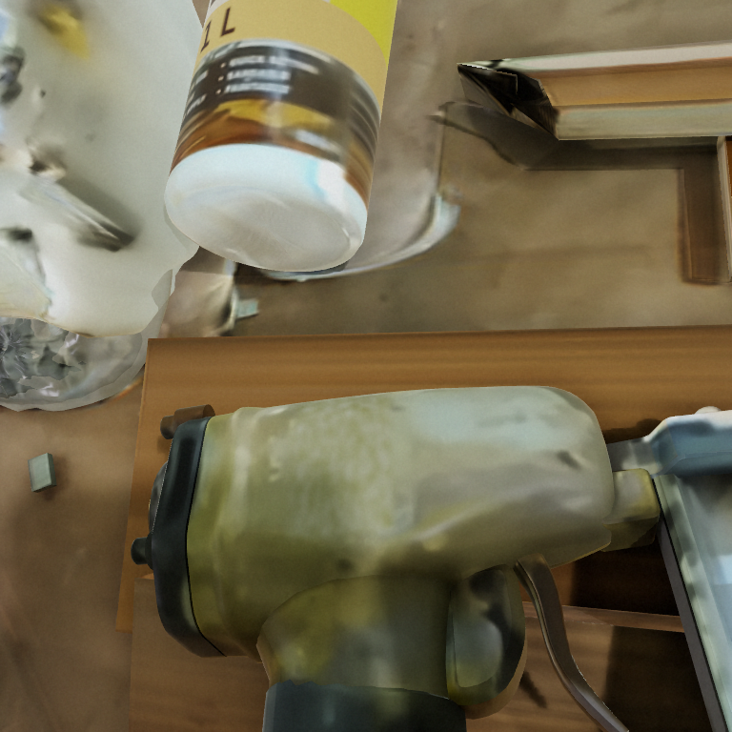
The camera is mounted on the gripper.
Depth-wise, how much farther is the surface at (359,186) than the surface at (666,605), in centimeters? 6cm
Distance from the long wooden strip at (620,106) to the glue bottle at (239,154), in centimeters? 13cm
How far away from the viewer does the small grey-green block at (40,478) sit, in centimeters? 31cm
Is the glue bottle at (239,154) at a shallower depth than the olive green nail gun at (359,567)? no
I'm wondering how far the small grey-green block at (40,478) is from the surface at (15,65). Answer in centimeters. 18cm
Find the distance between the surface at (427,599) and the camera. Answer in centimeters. 17cm
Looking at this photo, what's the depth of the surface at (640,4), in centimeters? 29cm
